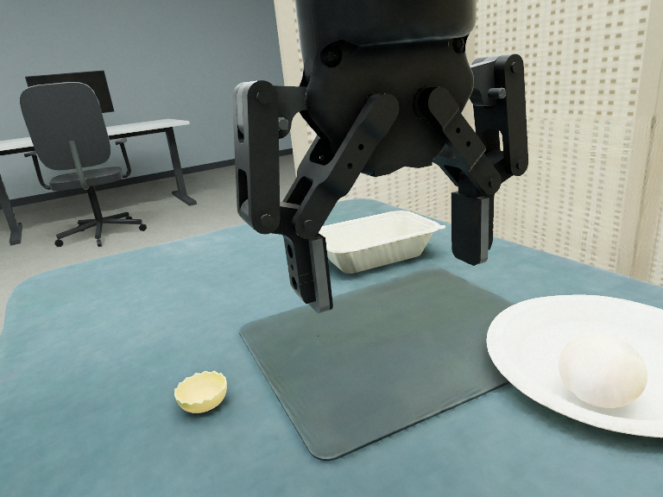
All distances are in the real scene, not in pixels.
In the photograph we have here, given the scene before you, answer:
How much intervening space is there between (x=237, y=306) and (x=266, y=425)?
239mm

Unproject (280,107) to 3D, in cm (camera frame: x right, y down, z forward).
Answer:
(-2.0, -5.7, 18.7)

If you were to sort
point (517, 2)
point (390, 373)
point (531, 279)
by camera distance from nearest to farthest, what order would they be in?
1. point (390, 373)
2. point (531, 279)
3. point (517, 2)

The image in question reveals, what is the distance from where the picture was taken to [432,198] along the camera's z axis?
1.260 m

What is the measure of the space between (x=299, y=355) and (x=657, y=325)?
356 millimetres

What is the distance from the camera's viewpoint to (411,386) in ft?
1.383

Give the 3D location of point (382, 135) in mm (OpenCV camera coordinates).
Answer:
(21, -47, 193)

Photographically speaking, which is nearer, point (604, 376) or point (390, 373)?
point (604, 376)

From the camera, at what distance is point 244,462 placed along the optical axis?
36.2 cm

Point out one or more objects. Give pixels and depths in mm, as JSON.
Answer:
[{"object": "dark grey mat", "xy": [344, 387], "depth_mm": 430}, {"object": "white tray", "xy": [355, 237], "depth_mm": 752}, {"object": "yellow toy half eggshell", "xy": [190, 395], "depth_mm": 441}]

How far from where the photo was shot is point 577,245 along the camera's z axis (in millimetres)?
1003

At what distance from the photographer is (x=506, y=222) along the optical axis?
1.182 m

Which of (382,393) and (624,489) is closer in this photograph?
(624,489)

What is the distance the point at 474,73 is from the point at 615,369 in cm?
25.7

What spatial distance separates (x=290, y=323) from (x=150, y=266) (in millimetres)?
354

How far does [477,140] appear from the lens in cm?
21.7

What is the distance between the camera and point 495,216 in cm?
121.1

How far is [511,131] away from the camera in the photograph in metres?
0.230
